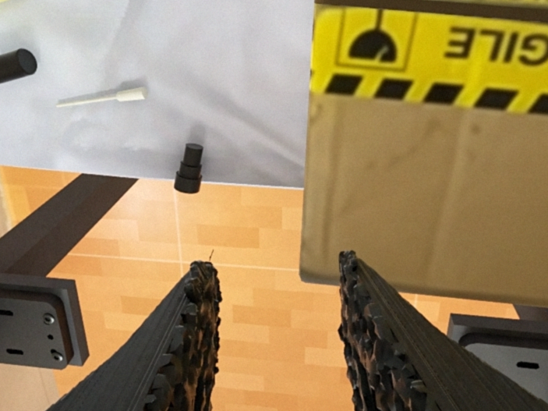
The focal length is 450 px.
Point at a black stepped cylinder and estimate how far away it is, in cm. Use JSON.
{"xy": [192, 161], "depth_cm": 30.2}
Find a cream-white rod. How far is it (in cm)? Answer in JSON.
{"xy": [125, 93], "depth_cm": 29.8}
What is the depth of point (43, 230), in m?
0.468
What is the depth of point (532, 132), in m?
0.158
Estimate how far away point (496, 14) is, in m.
0.156
